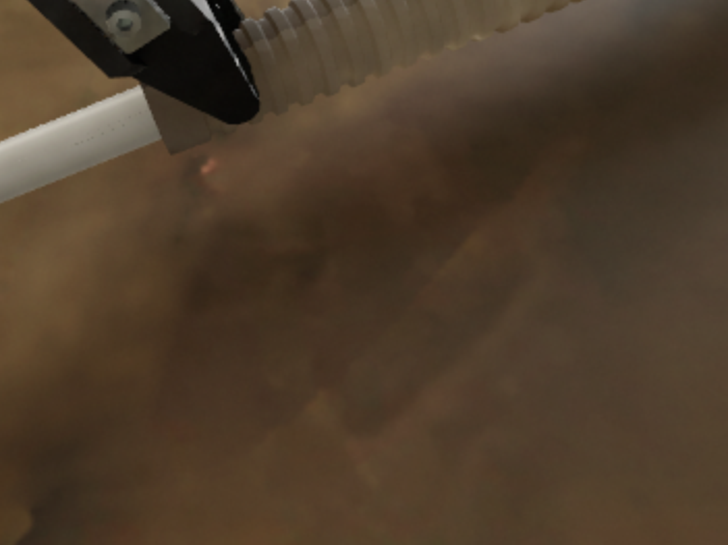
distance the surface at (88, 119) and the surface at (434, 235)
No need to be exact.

roughly 3 inches

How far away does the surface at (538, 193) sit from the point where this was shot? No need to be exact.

roughly 8 inches

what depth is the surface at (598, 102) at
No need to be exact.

roughly 8 inches

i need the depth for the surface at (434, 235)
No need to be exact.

roughly 8 inches

